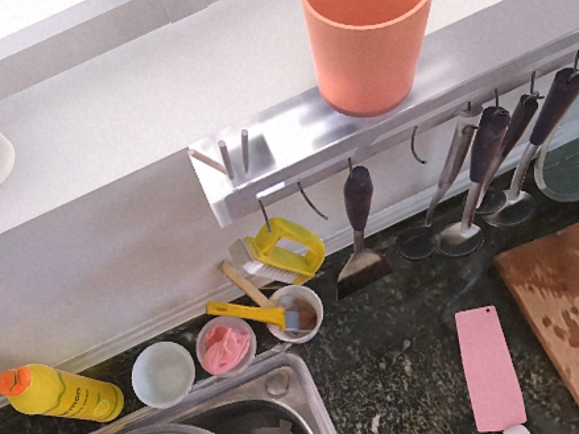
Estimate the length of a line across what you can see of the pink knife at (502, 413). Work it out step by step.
Actual span ≈ 7.0 cm
Opposite edges: (476, 422), (524, 406)
Span in pixels = √((524 - 476)² + (422 - 406)²) = 51 px
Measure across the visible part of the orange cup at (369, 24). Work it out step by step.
Actual span ≈ 8.7 cm
Opposite edges: (306, 24), (427, 24)
Span in pixels = 427 - 306 = 121 px
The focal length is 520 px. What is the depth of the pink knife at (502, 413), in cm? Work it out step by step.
Depth = focal length × actual span / span in pixels = 520 × 7.0 / 51 = 71.4 cm
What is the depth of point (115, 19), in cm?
49.2
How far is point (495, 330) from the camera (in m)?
0.756
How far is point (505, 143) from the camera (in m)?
0.558
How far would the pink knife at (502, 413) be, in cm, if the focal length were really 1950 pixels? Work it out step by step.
Depth = focal length × actual span / span in pixels = 1950 × 7.0 / 51 = 267.6 cm
